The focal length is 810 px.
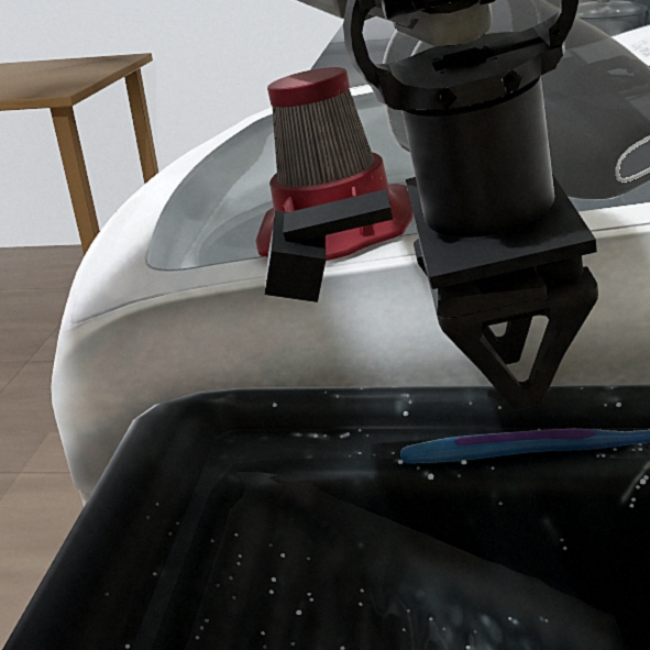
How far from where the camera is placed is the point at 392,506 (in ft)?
1.40

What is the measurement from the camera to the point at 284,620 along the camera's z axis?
365mm

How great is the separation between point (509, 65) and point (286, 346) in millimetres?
240

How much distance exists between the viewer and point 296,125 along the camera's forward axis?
19.71 inches

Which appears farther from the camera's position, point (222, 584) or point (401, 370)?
point (401, 370)

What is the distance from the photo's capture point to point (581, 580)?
0.43m

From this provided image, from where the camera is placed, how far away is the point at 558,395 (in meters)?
0.45

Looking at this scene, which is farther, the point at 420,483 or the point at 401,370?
the point at 401,370

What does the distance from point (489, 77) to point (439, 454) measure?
0.20m

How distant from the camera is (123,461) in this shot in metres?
0.42

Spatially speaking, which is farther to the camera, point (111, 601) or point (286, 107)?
point (286, 107)

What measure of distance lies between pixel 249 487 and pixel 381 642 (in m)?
0.10

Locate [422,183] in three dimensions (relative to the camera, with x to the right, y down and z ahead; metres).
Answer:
(0.041, -0.060, 0.340)

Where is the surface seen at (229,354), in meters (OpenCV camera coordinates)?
(-0.059, 0.018, 0.501)

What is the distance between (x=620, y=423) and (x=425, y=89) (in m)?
0.23

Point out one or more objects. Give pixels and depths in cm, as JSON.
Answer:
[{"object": "blue toothbrush", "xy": [521, 438], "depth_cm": 42.2}]

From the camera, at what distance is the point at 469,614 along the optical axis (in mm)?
410

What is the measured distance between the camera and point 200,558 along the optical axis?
1.239 feet
